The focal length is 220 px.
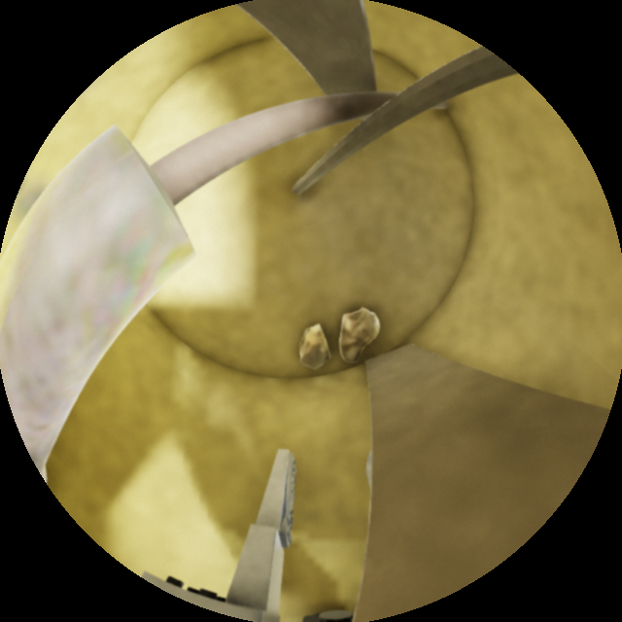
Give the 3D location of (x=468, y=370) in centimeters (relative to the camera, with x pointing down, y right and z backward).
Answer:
(2.3, 6.1, -6.6)

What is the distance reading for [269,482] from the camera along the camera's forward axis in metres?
0.06

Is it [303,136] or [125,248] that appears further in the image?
[303,136]

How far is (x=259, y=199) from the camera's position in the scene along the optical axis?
11.4 centimetres

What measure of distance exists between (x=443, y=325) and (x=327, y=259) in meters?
0.10

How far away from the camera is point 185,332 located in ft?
0.48

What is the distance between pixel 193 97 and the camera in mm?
77

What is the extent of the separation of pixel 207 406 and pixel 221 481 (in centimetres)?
5.2

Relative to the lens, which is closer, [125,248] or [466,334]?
[125,248]

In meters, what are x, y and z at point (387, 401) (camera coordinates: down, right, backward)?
(0.039, 0.033, -0.084)

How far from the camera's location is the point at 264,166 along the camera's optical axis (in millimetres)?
106

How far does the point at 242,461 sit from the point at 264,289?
4.25 inches

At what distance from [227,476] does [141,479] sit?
4.8 cm

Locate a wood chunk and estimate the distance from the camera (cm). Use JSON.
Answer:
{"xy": [315, 345], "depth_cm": 14.7}

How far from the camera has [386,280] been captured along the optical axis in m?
0.14

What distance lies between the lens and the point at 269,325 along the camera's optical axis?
0.15 meters

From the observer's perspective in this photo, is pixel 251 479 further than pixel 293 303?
No

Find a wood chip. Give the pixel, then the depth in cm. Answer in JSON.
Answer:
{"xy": [362, 333], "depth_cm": 14.2}

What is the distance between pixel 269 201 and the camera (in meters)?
0.12
